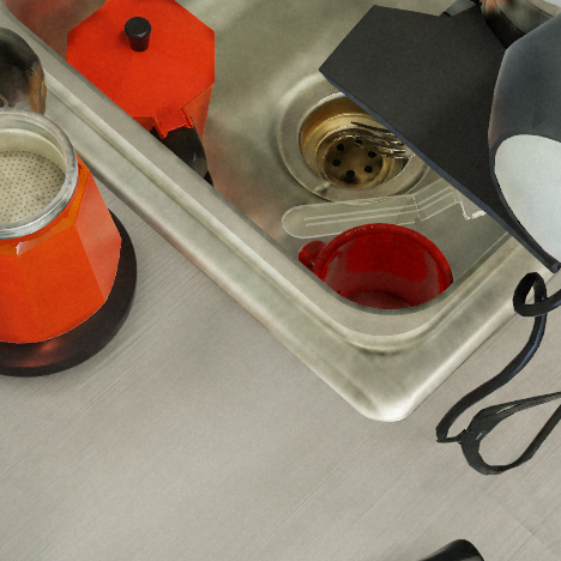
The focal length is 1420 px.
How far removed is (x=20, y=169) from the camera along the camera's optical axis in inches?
27.94

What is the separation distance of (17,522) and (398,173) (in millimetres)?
459

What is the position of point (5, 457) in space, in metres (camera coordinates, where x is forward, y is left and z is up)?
(0.729, 0.140, -0.090)

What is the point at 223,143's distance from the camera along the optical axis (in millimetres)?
1038

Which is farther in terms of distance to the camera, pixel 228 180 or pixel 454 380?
pixel 228 180

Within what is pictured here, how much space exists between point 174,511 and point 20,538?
7.7 cm

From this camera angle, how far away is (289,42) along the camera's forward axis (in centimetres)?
108.0

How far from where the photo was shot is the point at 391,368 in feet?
2.468

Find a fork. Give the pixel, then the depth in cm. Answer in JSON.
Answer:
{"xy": [404, 148], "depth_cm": 104.1}

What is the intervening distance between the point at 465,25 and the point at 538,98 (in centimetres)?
16.8

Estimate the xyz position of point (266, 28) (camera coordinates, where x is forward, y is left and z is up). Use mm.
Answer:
(1086, 11, 194)

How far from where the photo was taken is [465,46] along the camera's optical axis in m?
0.578

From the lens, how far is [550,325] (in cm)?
77.1

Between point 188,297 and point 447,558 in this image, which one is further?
point 188,297

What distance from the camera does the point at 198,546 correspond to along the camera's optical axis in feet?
2.324

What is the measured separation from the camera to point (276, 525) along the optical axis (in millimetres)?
714

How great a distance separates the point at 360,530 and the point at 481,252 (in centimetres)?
33.4
